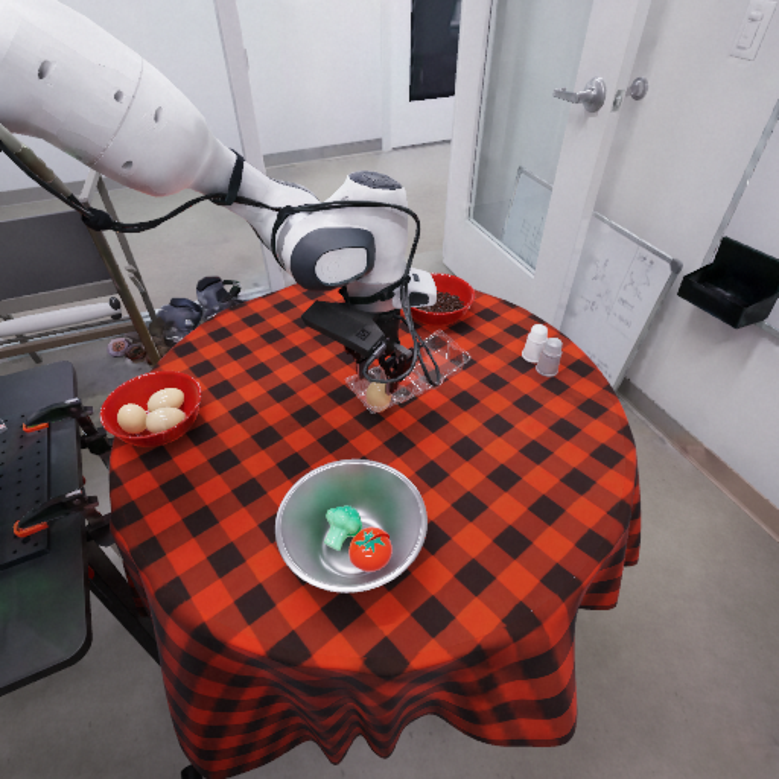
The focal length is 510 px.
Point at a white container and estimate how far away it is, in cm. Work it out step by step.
Pixel: (536, 341)
Edges: (528, 360), (543, 325)
Size in pixels = √((543 - 528)² + (360 - 325)²) = 38 px
Physical size ≈ 7.7 cm
Distance = focal length × physical size / size in pixels = 510 × 7.7 / 38 = 103.3 cm
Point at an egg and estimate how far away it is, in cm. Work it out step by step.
Pixel: (134, 422)
Edges: (132, 404), (132, 433)
Size in pixels = 433 - 404 = 29 px
Physical size ≈ 5.0 cm
Distance = focal length × physical size / size in pixels = 510 × 5.0 / 29 = 87.9 cm
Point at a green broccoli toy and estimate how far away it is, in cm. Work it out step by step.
Pixel: (344, 527)
Edges: (330, 527), (362, 529)
Size in pixels = √((362 - 330)² + (529 - 527)²) = 32 px
Physical size ≈ 4.5 cm
Distance = focal length × physical size / size in pixels = 510 × 4.5 / 32 = 71.7 cm
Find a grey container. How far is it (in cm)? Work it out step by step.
Pixel: (553, 355)
Edges: (545, 375), (553, 337)
Size in pixels = √((553 - 545)² + (375 - 337)²) = 39 px
Physical size ≈ 7.6 cm
Distance = focal length × physical size / size in pixels = 510 × 7.6 / 39 = 99.4 cm
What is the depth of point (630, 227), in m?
1.738
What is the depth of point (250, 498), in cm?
78.3
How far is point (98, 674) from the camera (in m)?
1.280
